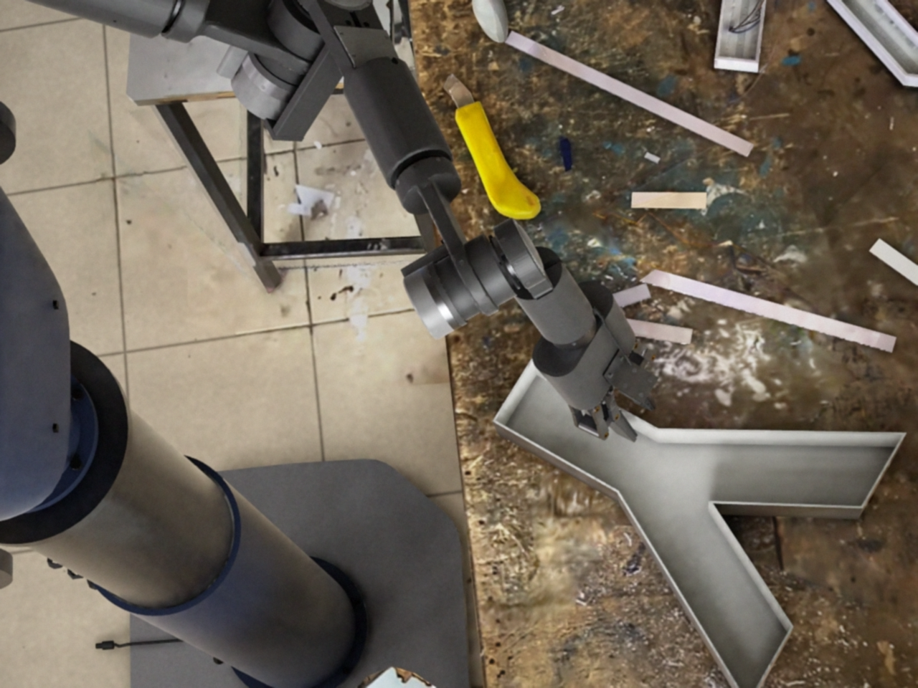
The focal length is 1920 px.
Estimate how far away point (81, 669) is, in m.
2.845
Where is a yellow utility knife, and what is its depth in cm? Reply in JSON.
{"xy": [485, 151], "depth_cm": 192.8}
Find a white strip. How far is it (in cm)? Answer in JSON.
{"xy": [789, 314], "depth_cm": 185.9}
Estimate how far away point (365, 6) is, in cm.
165.6
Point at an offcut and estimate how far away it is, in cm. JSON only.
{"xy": [667, 202], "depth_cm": 190.6}
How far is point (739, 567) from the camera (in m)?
1.796
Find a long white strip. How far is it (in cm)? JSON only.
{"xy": [734, 142], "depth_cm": 191.5}
